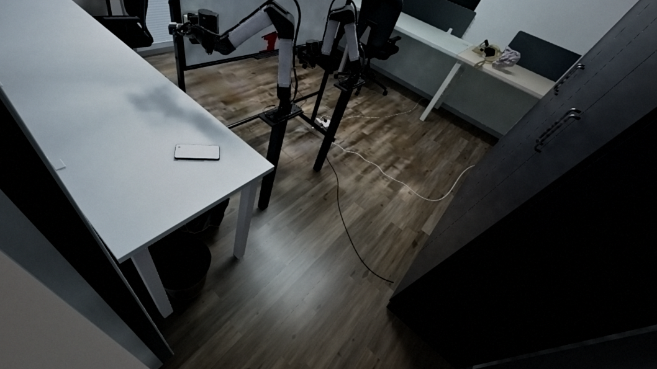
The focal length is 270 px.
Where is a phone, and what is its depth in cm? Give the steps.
Pixel: (187, 151)
Edges: (174, 151), (219, 152)
Size in the image = √((219 − 174)² + (152 − 151)²) = 45 px
True size ≈ 16.1 cm
Depth = focal length × true size / size in the image = 270 × 16.1 / 45 = 96.6 cm
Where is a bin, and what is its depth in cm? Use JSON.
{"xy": [176, 276], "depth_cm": 144.2}
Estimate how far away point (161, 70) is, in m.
2.723
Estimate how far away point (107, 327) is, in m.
0.657
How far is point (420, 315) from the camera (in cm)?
142.1
